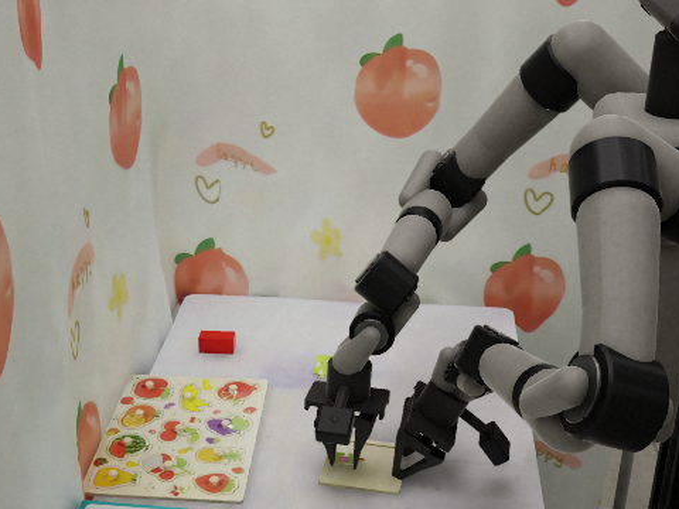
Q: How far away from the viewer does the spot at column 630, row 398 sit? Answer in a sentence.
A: Its depth is about 2.9 ft.
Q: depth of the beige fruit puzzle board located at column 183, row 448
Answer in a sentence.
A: Its depth is about 4.6 ft.
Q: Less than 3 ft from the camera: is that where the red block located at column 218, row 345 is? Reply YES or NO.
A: NO
